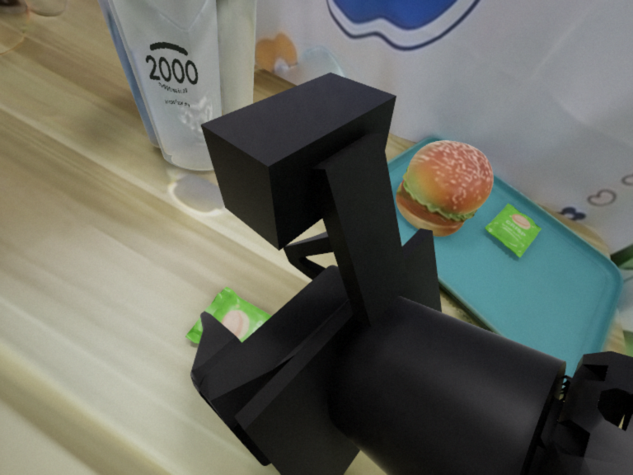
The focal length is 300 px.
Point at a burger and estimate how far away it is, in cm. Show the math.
Position in the image: (433, 183)
Endpoints: (407, 168), (481, 205)
Span in pixels = sqrt((481 - 407)^2 + (205 - 168)^2) = 83 px
Real span ≈ 8.7 cm
Depth = focal length * real span / span in pixels = 300 * 8.7 / 83 = 31.4 cm
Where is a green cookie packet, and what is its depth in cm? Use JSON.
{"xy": [514, 227], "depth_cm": 36.1}
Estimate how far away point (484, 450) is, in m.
0.07
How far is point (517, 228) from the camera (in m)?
0.36
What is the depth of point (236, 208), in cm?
7.5
